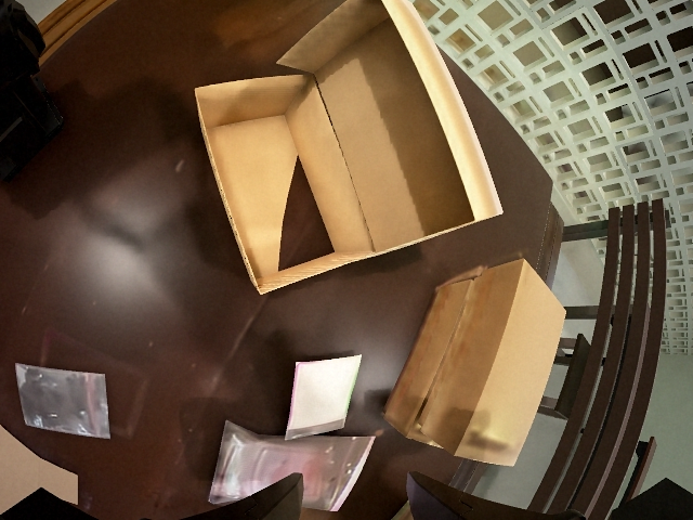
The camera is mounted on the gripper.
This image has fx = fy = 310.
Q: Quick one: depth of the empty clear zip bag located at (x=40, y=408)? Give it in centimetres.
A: 13
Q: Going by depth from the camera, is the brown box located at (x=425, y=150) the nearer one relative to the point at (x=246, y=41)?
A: Yes.
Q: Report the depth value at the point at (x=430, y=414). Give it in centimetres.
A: 19
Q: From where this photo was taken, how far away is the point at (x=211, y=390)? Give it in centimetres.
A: 19
